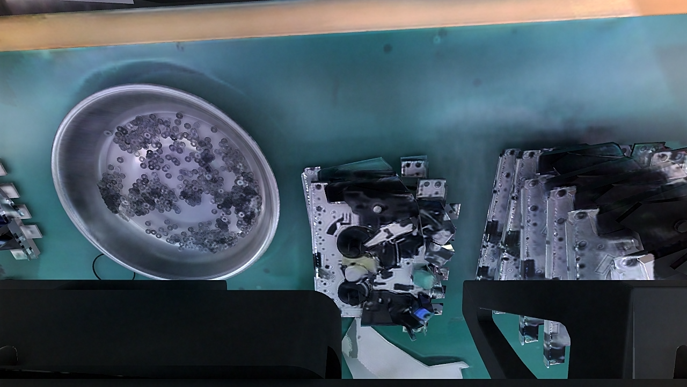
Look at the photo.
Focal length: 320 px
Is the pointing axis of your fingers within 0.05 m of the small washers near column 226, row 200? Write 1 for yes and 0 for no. 0
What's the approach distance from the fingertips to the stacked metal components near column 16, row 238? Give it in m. 0.088 m.
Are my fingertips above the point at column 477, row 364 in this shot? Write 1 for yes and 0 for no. 1.
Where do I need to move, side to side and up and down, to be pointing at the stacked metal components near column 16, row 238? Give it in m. Left 0.226 m; up 0.003 m.
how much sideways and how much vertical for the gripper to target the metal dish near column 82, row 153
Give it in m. Left 0.157 m; up 0.060 m.
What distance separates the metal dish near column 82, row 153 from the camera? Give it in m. 0.194 m.
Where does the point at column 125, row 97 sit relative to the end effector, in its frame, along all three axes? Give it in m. Left 0.117 m; up 0.090 m; forward 0.047 m.
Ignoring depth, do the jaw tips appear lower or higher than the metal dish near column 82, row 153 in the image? Lower.
